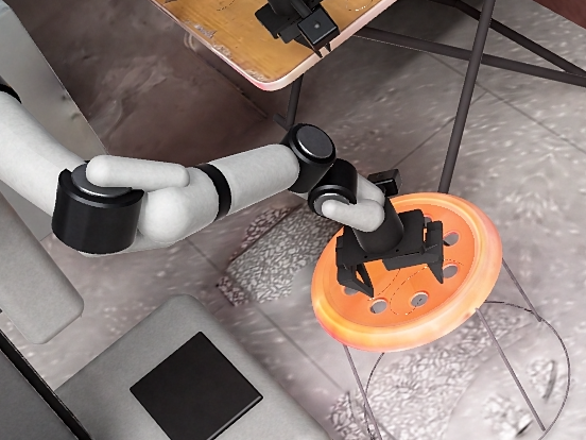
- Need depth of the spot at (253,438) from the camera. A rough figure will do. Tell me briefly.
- Around 2.2 m.
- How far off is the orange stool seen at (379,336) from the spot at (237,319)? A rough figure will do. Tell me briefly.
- 0.6 m or so.
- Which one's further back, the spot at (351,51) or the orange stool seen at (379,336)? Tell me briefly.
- The spot at (351,51) is the more distant one.
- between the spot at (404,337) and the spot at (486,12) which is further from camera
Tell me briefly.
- Looks like the spot at (486,12).
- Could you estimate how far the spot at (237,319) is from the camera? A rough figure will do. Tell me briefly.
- About 2.6 m.
